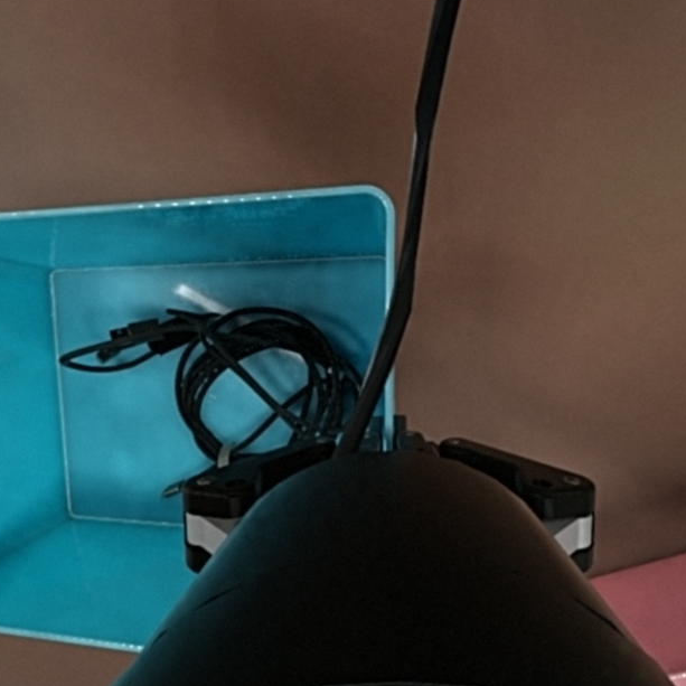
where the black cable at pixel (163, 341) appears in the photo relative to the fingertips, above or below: Above.
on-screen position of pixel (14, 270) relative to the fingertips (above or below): Above.
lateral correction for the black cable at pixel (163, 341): Left: 17.3 centimetres.
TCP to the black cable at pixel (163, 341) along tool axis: 7.6 centimetres.
